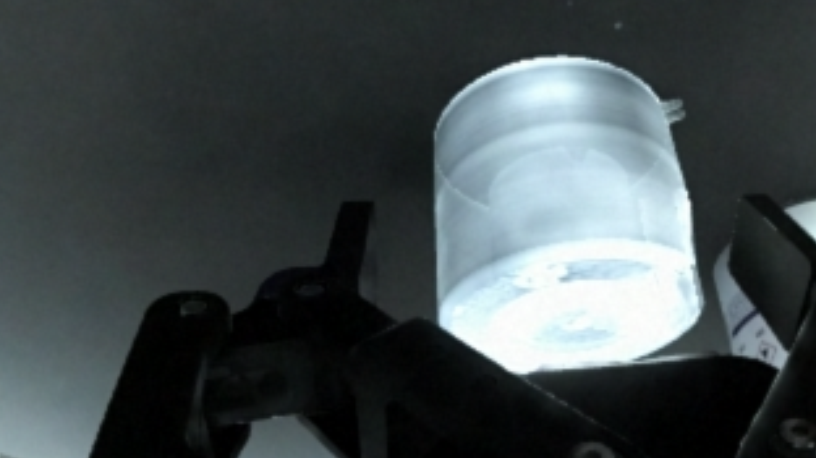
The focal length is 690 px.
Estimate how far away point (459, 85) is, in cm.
15.8
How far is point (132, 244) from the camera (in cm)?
20.5
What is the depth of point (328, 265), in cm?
12.1
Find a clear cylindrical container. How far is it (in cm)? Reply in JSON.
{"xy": [540, 260], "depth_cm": 12.1}
